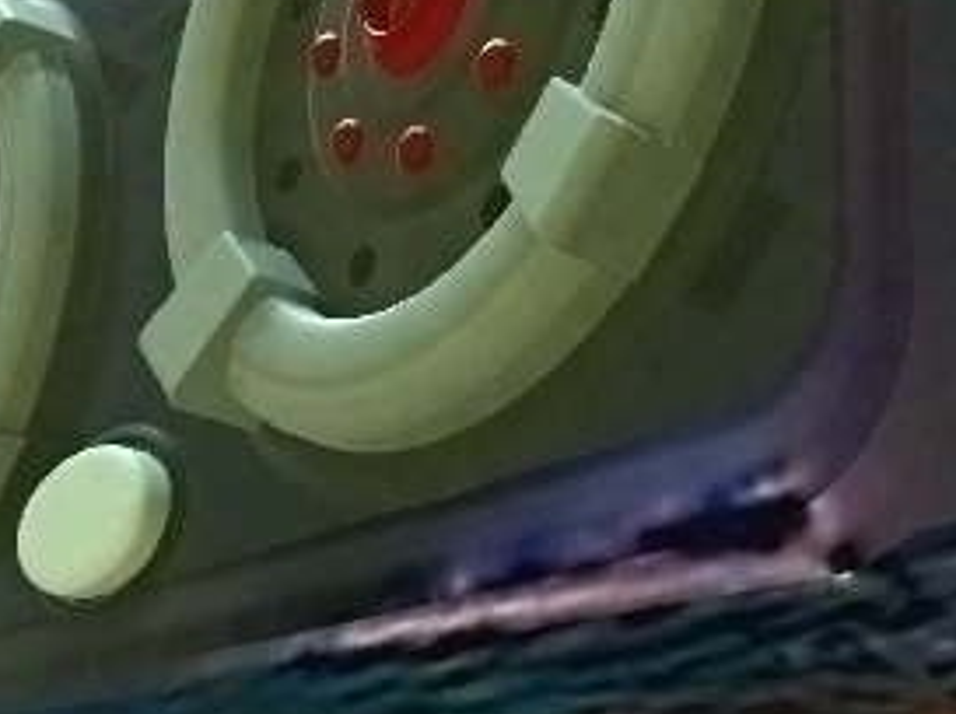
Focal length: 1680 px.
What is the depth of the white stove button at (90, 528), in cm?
19.3
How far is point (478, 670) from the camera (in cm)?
13.6
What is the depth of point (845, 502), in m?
0.11
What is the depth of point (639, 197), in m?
0.13
